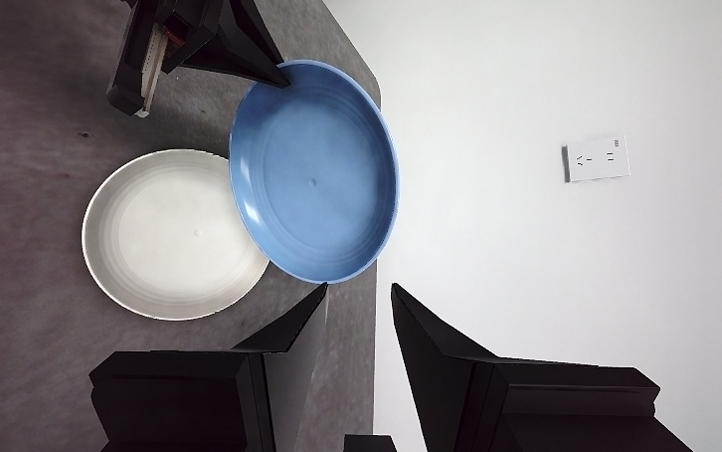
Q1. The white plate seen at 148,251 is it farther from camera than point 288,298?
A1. no

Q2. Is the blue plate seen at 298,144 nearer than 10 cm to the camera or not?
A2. no

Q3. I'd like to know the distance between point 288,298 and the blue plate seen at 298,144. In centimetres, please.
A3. Estimated: 29.3 cm.

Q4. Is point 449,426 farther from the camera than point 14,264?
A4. no

